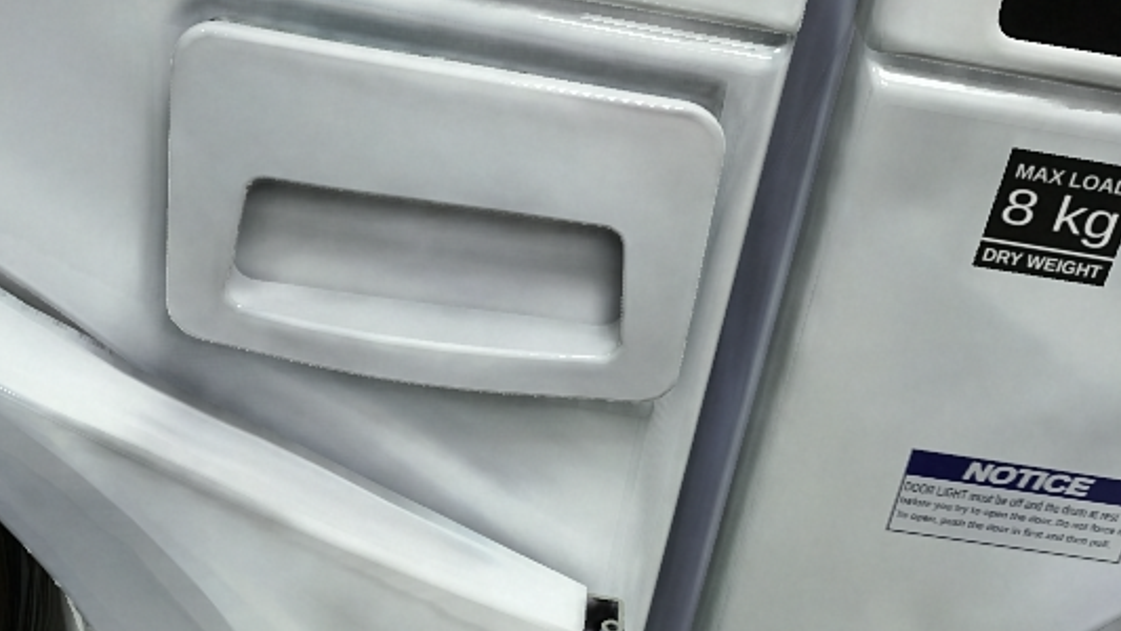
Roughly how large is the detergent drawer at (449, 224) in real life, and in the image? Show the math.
Real size ≈ 13.8 cm
Endpoints: (168, 176), (700, 268)
Size in pixels = √((700 − 168)² + (268 − 176)²) = 540 px
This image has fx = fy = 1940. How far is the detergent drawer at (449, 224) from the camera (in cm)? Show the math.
Depth = focal length × real size ÷ size in pixels = 1940 × 13.8 ÷ 540 = 49.6 cm
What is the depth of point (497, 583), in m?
0.560
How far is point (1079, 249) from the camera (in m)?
0.515
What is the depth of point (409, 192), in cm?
49.0
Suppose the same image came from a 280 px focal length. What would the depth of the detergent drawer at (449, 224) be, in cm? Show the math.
Depth = focal length × real size ÷ size in pixels = 280 × 13.8 ÷ 540 = 7.2 cm
